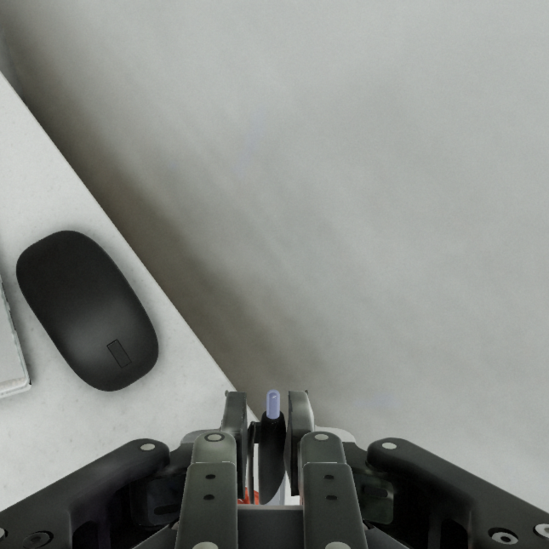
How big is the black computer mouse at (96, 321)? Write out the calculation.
Physical span ≈ 11.4 cm
Opposite edges: (42, 238), (135, 381)
Apparent span = sqrt((135 - 42)^2 + (381 - 238)^2) = 171 px
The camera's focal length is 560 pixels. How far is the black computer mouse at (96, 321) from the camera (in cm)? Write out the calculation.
Distance = focal length * physical span / apparent span = 560 * 11.4 / 171 = 37.3 cm
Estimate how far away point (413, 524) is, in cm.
15.7
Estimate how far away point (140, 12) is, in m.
0.325
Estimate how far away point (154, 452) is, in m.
0.152
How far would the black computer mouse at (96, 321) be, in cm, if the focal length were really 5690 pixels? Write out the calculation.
Distance = focal length * physical span / apparent span = 5690 * 11.4 / 171 = 379.3 cm
